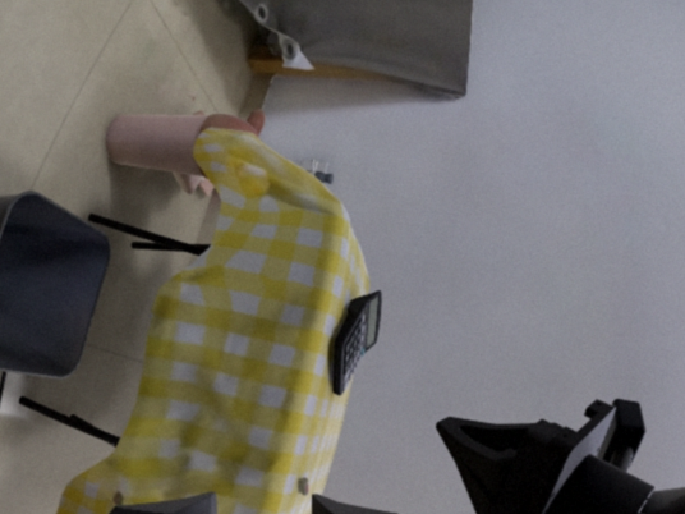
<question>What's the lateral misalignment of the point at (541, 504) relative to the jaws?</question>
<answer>13.9 centimetres to the right.</answer>
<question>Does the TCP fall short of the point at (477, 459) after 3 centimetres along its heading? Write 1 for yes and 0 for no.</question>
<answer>1</answer>
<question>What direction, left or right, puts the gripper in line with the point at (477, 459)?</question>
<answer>Should be right.</answer>
